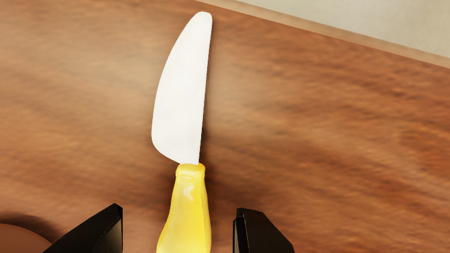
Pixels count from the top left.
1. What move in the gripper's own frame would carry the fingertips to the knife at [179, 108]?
0.003 m left, 0.046 m up, 0.022 m forward
